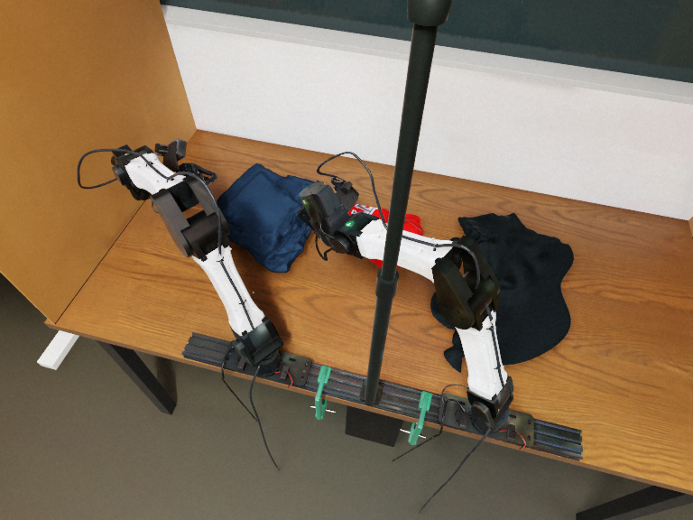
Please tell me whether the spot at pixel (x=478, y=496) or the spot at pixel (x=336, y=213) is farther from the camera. the spot at pixel (x=478, y=496)
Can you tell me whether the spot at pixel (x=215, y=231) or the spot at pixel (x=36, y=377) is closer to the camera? the spot at pixel (x=215, y=231)
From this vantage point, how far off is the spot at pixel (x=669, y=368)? around 1.09 meters
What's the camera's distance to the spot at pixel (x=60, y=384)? around 1.80 meters
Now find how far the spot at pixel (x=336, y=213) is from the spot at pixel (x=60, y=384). around 1.55 meters
